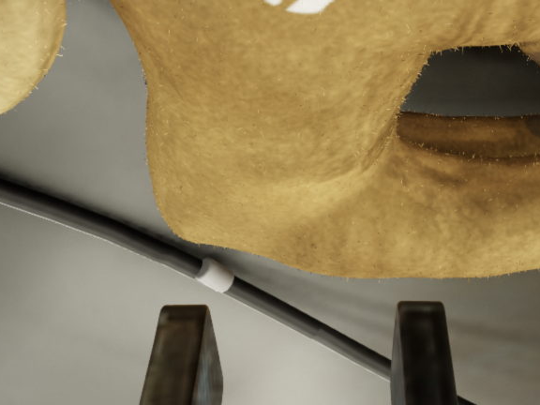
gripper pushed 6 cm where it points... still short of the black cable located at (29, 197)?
Yes
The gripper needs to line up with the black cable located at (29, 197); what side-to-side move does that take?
85 mm left
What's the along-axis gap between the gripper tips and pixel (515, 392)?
Roughly 115 mm
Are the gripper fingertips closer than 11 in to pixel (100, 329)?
Yes
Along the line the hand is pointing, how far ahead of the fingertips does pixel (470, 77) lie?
Roughly 96 mm
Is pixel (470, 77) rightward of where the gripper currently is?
Yes
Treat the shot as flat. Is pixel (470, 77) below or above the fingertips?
Above
